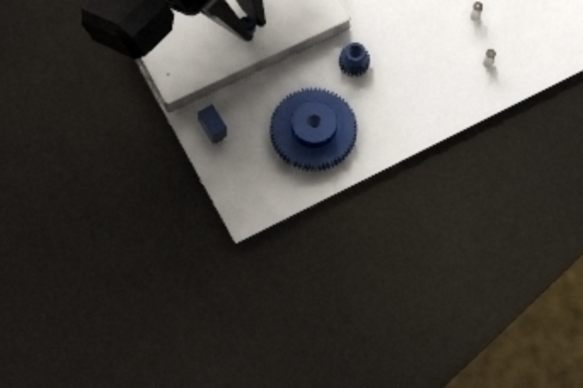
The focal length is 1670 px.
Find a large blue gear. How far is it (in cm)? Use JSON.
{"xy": [300, 106], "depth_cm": 120.1}
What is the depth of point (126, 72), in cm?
122.2
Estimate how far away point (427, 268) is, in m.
1.19
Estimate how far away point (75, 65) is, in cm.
121.8
